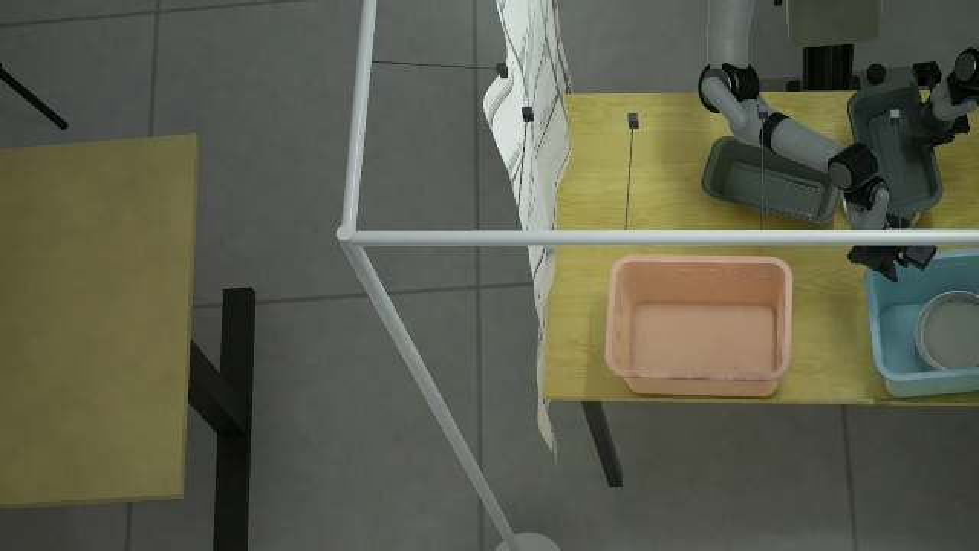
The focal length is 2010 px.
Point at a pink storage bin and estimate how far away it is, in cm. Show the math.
Location: (679, 328)
Edge pixels: (605, 323), (792, 326)
Size in the image = sqrt((792 - 605)^2 + (326 - 323)^2) = 187 px
Real size ≈ 32.3 cm
Distance from the camera = focal length * real size / size in the image = 2010 * 32.3 / 187 = 347.2 cm
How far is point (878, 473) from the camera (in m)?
4.300
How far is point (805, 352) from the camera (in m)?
3.639
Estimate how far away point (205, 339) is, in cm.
465.3
